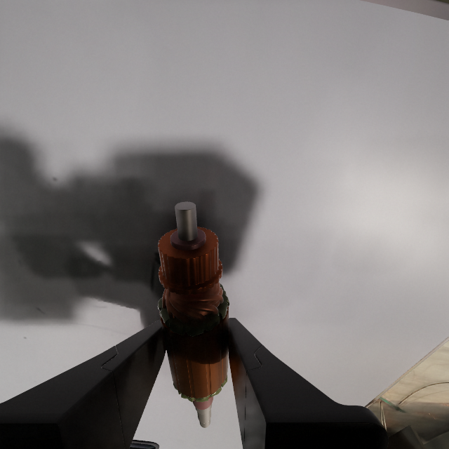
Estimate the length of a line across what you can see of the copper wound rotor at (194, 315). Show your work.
True size ≈ 3.0 cm
Edges: (159, 315), (228, 315)
Size in the image = 228 - 159 = 69 px
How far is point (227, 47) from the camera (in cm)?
7.5
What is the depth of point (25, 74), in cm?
7.8
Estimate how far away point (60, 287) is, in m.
0.124
